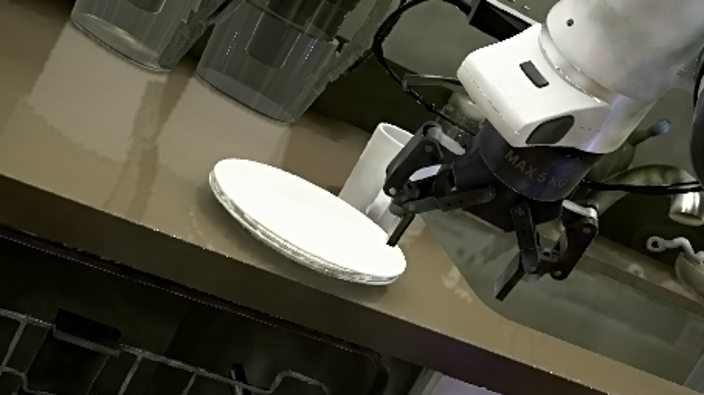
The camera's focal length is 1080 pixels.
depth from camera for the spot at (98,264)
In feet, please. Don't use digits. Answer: three feet
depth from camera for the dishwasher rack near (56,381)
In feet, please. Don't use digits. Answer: three feet
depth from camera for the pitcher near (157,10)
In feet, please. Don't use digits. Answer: four feet
